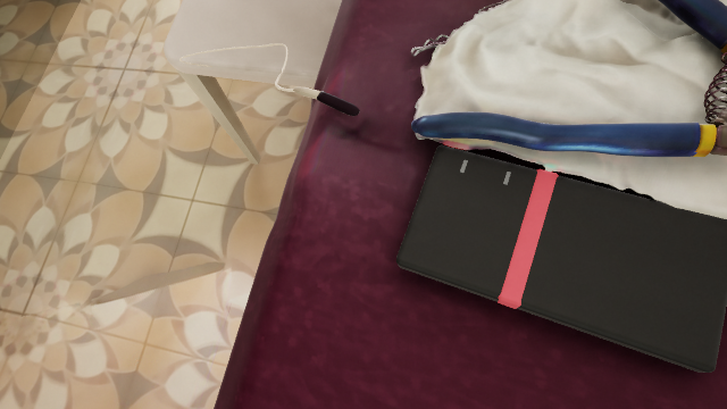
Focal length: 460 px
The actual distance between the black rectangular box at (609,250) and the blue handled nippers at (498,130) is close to 75 mm.
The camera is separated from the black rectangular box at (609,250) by 207 mm.
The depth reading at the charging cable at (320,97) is 274 mm.
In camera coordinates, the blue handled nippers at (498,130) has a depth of 223 mm.
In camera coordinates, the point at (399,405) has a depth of 216 mm.
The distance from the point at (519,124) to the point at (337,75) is 119 mm.
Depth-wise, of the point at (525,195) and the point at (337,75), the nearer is the point at (525,195).
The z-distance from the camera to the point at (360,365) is 225 mm.
